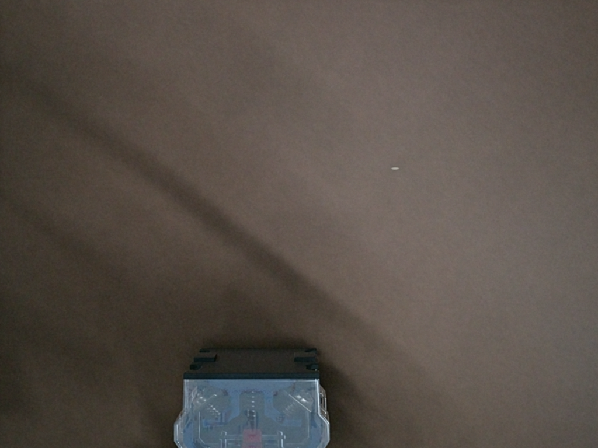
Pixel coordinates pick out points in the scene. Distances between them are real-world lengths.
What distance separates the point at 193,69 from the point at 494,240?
9.4 centimetres

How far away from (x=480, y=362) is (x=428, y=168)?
5.6 cm

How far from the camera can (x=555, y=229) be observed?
0.188 meters

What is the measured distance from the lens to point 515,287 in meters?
0.190

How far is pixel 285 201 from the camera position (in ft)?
0.615

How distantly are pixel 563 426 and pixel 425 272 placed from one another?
5.9 cm

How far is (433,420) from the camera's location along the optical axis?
7.62 inches

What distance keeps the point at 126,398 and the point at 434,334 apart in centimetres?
8.7

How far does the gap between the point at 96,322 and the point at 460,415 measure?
10.5 centimetres

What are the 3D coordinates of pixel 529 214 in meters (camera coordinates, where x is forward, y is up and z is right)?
(0.188, 0.003, 0.063)

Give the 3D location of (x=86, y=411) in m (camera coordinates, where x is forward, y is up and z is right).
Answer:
(0.193, -0.052, -0.060)

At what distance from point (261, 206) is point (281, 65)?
0.125 feet

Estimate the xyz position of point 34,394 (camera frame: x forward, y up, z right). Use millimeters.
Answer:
(193, -47, -74)

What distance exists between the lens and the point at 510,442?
19.4cm

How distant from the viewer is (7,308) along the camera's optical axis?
190mm

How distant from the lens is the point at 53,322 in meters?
0.191

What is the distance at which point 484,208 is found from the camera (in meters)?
0.188

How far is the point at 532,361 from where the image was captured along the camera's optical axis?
192 millimetres
